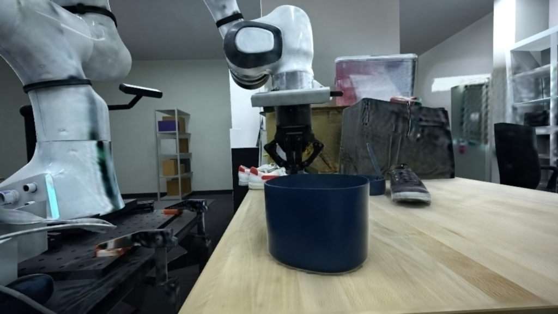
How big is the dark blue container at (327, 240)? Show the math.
Real size ≈ 12.2 cm
Edges: (266, 223), (369, 223)
Size in pixels = 369 − 266 = 103 px
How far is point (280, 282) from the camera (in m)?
0.237
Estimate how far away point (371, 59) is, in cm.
123.5
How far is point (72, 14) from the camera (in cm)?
40.6
